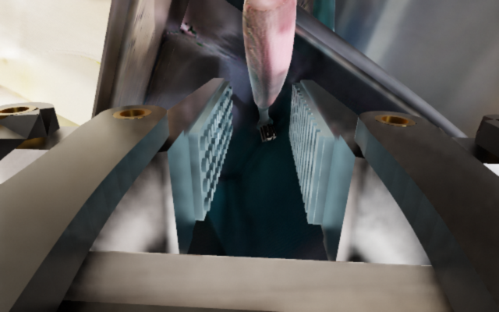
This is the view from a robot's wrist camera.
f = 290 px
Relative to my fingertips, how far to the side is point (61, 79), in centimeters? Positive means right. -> -12.9
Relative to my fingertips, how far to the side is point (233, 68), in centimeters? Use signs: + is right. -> -1.8
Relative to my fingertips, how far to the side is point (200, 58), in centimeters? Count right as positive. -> -3.6
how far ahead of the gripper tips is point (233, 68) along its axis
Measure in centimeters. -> 6.9
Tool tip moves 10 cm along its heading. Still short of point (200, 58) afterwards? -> no
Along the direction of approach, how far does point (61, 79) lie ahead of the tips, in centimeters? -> 7.0
